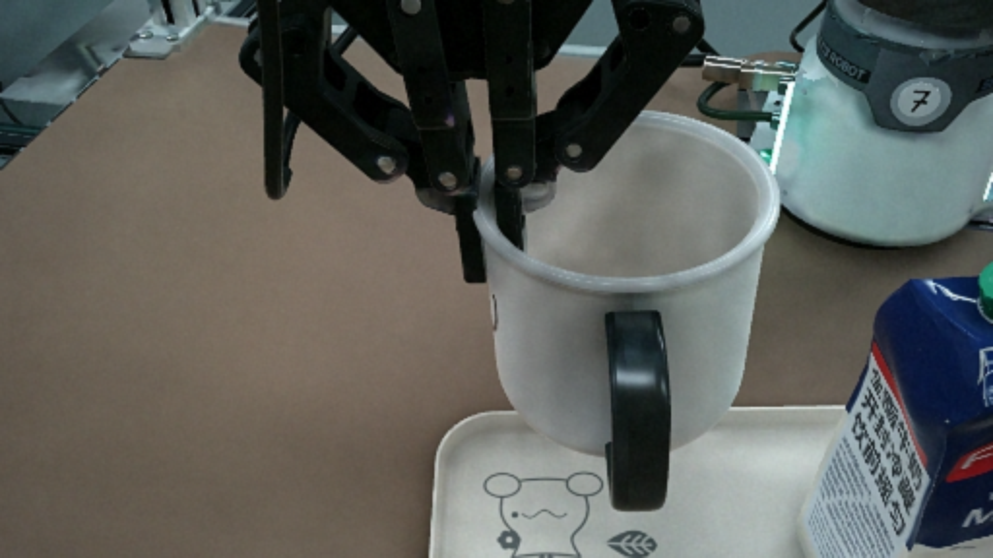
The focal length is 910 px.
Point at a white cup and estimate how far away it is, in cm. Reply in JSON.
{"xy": [685, 229], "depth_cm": 33.7}
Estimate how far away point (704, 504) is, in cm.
48.9
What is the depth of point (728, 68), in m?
0.708
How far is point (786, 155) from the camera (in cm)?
64.9
